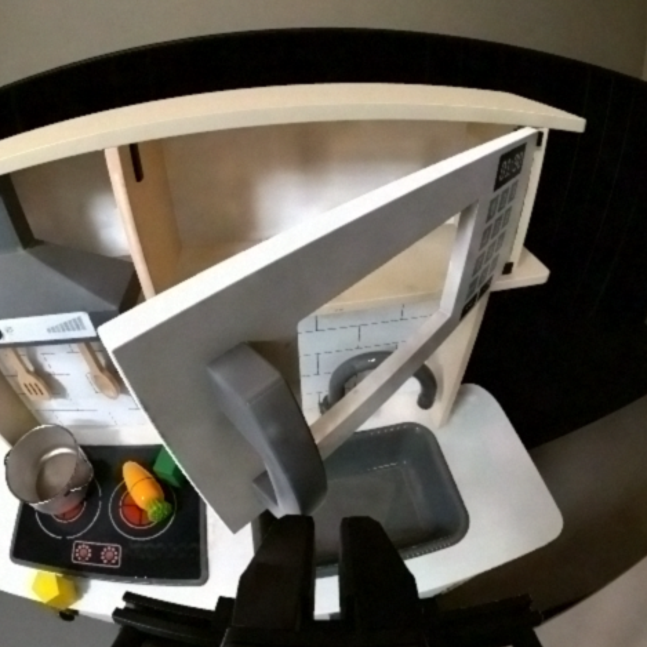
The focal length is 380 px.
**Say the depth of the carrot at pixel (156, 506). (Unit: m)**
0.362 m

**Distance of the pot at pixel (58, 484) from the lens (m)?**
0.395 m

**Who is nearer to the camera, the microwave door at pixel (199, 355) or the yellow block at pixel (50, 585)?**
the microwave door

